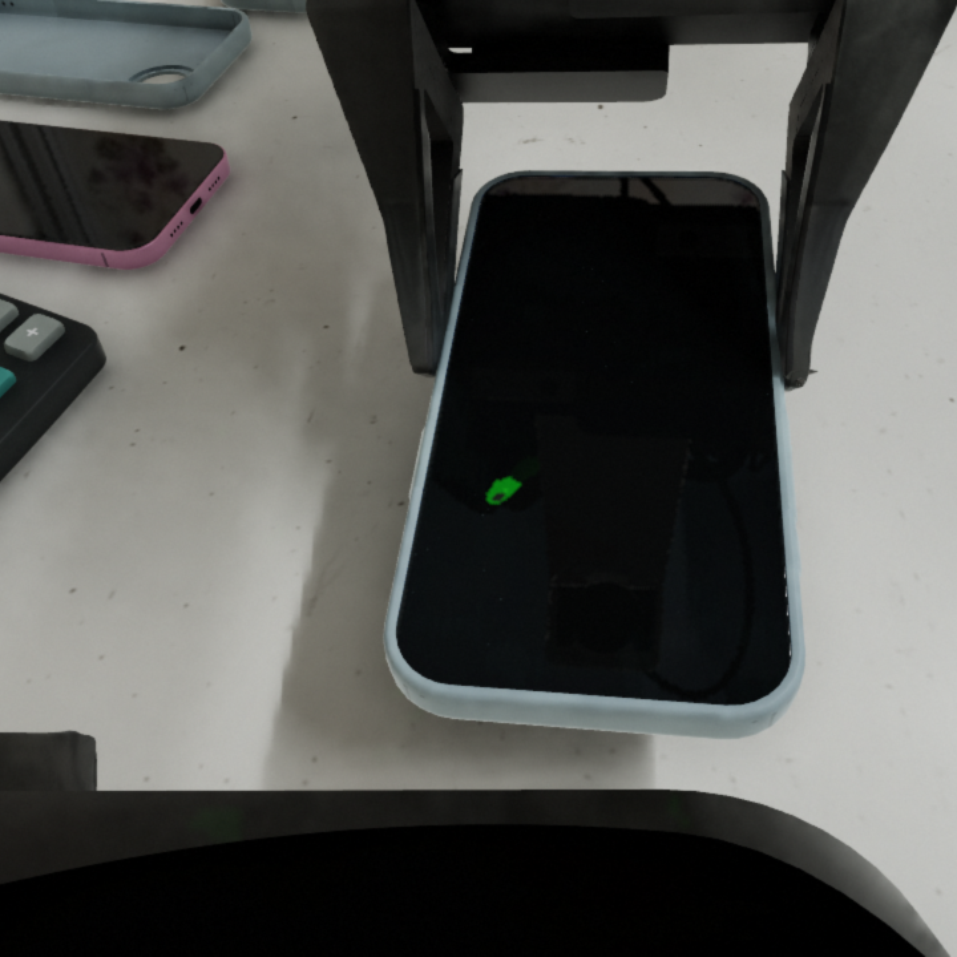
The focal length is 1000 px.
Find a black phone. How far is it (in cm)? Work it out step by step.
Location: (649, 423)
Edges: (433, 438), (777, 442)
Apparent size = √((777 - 433)² + (442 - 438)²) = 344 px
Real size ≈ 7.0 cm
Distance from the camera = focal length × real size / apparent size = 1000 × 7.0 / 344 = 20.3 cm
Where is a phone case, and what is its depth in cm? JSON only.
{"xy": [606, 713], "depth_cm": 16.8}
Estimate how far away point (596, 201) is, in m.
0.251
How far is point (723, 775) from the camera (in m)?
0.206
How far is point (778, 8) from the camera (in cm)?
19.8
